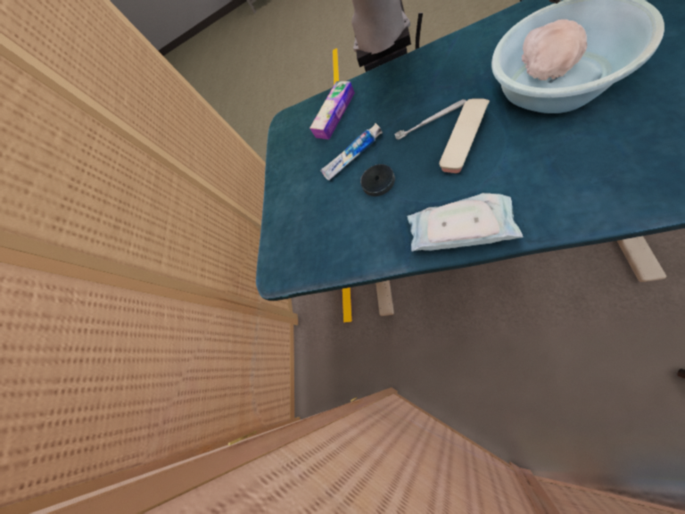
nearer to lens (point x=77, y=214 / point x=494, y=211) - point x=494, y=211
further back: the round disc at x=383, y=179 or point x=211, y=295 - point x=211, y=295
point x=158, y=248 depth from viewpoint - 82.1 cm
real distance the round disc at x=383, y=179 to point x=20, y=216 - 80.3 cm
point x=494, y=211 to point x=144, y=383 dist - 93.7 cm
